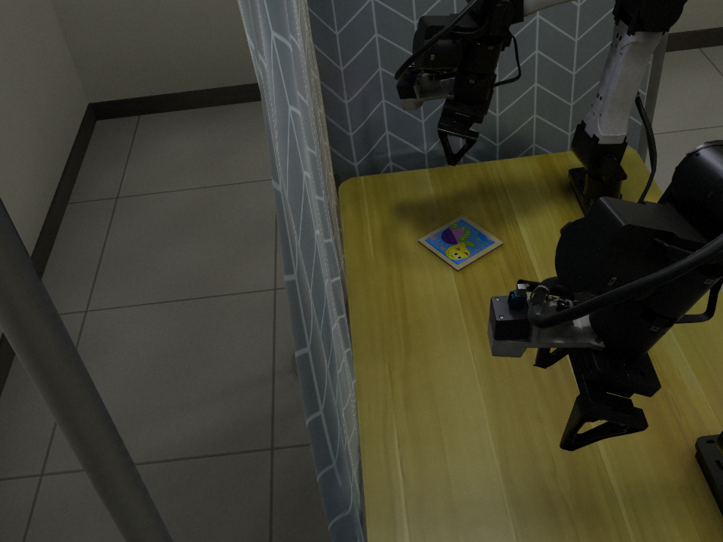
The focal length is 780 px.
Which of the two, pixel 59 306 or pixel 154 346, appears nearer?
pixel 154 346

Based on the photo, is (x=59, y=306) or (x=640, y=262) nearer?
(x=640, y=262)

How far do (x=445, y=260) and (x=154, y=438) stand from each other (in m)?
1.090

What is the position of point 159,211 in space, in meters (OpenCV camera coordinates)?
(-0.730, -0.213, 2.809)

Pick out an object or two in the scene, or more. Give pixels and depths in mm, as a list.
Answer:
- sea turtle puzzle board (497,242): 1383 mm

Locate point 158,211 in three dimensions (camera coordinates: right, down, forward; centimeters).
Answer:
(-73.2, -21.3, 280.9)

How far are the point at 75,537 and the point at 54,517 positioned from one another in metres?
0.088

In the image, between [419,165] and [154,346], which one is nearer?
[419,165]

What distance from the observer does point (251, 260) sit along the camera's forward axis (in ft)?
8.409

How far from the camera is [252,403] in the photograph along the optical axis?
2.119 metres

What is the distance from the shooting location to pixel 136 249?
2660 mm

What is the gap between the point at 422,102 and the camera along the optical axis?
124.6 centimetres

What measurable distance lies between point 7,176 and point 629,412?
2.290m

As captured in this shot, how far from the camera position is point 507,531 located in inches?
38.70

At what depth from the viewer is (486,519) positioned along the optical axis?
99.8 centimetres

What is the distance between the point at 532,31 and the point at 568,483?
83.3cm

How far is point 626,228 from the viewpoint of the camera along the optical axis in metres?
0.552

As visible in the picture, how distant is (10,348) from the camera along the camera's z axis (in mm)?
2315
